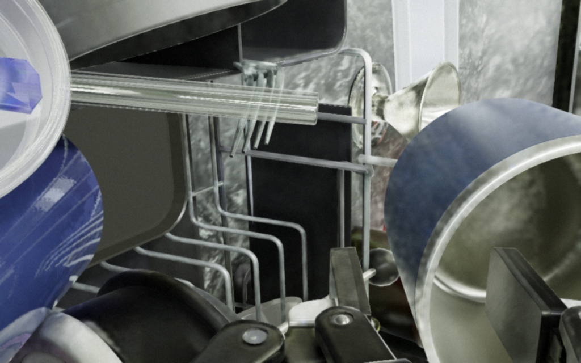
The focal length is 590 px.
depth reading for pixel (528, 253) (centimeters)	23.1
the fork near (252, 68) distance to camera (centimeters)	22.1
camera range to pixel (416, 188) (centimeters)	19.0
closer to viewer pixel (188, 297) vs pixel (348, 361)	pixel (348, 361)
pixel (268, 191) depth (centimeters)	37.8
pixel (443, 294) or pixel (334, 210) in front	pixel (443, 294)
